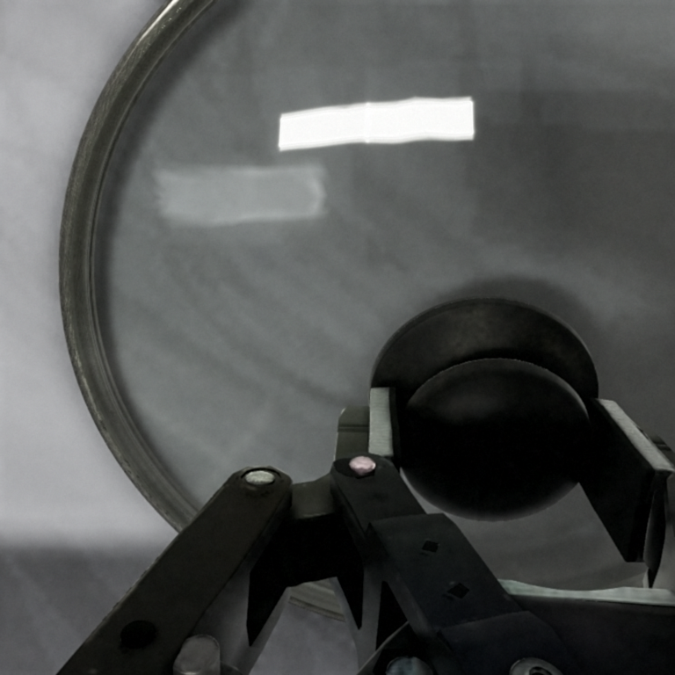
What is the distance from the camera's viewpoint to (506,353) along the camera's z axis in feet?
0.505

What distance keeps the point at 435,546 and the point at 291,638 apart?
200 mm

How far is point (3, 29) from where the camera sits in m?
0.169

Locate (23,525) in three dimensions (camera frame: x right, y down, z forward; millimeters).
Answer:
(-120, 72, 245)

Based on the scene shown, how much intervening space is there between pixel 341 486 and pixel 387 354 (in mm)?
55

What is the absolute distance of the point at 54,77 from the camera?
17.4cm

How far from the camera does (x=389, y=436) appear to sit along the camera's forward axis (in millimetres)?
133

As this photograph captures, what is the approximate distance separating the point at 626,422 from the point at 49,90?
170 millimetres

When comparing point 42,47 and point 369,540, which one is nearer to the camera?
point 369,540

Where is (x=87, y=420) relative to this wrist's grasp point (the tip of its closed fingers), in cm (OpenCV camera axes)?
(-12.4, 0.7, 5.6)

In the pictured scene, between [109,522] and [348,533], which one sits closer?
[348,533]

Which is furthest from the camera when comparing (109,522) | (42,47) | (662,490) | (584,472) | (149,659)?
(109,522)

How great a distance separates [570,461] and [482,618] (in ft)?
0.250

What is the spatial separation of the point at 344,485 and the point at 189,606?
0.120ft

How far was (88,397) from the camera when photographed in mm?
202

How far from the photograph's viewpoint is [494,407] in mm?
139

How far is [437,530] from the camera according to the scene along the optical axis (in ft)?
0.306

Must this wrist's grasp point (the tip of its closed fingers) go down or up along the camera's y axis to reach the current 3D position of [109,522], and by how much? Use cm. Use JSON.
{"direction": "down", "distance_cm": 4.8}

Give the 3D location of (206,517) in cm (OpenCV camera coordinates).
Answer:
(-2.1, 2.9, 10.3)

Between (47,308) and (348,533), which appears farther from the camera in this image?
(47,308)

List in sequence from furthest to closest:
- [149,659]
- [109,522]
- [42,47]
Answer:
[109,522], [42,47], [149,659]

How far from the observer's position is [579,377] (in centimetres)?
15.9

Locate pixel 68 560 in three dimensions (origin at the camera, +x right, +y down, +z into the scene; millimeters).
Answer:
(-105, 87, 252)

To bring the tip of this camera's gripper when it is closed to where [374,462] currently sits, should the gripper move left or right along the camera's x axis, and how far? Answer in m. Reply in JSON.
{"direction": "left", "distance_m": 0.031}

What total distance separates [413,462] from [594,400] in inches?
1.81

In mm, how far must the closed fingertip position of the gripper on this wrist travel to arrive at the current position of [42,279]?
139

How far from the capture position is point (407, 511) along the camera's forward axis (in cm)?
10.6
